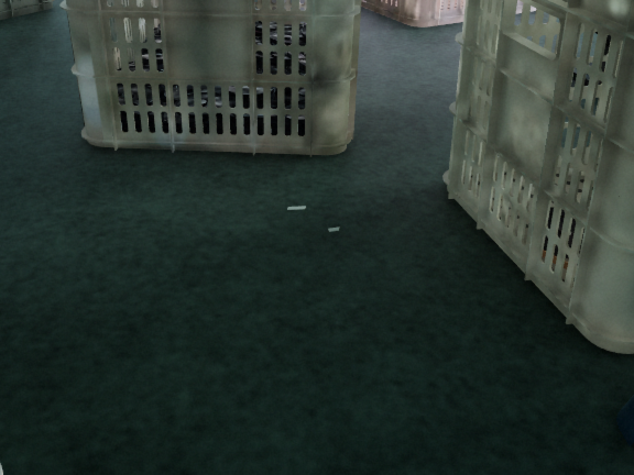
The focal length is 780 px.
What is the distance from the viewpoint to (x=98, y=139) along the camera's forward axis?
3.069ft

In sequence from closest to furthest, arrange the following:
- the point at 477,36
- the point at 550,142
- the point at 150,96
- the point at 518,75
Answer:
the point at 550,142 < the point at 518,75 < the point at 477,36 < the point at 150,96

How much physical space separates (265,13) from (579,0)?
1.240 feet

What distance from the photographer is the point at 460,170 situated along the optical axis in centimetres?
82.6

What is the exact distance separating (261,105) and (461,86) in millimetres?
321

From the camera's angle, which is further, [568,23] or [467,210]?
[467,210]

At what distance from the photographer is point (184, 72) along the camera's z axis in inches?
35.03

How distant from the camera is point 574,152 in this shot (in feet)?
3.000

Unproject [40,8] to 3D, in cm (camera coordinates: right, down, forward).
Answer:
(-53.4, -44.2, 148.7)

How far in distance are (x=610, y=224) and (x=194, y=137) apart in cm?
51.7

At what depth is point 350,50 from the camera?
2.927ft

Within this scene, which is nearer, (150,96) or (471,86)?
(471,86)

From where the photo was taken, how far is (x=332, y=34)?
2.840 ft

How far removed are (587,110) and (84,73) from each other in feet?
1.876

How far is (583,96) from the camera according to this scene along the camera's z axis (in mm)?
880

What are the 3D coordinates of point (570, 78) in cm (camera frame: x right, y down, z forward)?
(19.9, -12.4, 60.9)

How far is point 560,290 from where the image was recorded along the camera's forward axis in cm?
66.6

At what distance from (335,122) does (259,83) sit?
0.101m

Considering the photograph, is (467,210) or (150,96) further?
(150,96)

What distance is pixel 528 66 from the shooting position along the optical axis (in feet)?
2.178

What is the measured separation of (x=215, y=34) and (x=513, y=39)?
35.2 cm

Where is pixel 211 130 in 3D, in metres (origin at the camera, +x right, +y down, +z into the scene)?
(-0.126, -0.128, 0.926)

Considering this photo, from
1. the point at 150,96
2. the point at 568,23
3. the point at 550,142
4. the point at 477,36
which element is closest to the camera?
the point at 568,23
